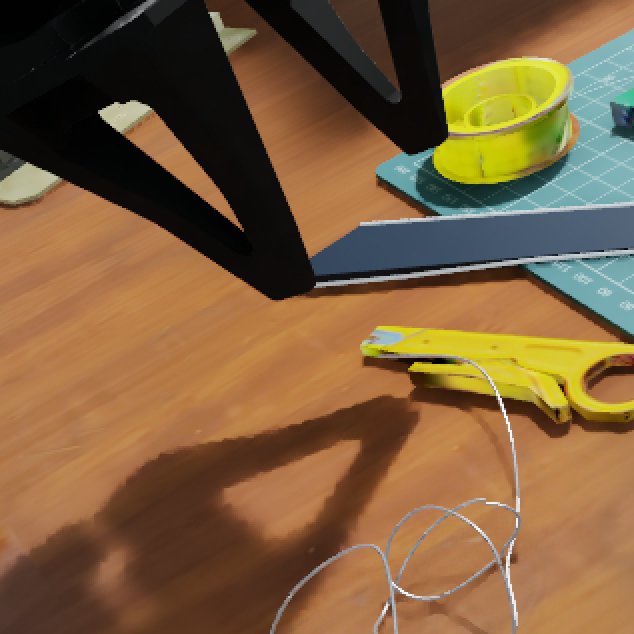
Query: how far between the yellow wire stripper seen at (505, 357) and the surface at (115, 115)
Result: 25.7 cm
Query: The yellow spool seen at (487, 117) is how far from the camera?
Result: 47.1 cm
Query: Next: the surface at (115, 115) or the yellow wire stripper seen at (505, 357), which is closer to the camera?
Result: The yellow wire stripper seen at (505, 357)
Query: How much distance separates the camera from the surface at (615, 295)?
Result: 38.0 cm
